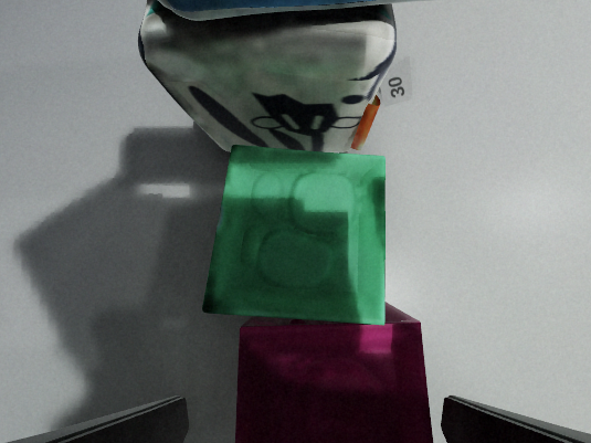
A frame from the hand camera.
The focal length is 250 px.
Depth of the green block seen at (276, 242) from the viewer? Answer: ~81 millimeters
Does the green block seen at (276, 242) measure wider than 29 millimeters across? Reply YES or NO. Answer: YES
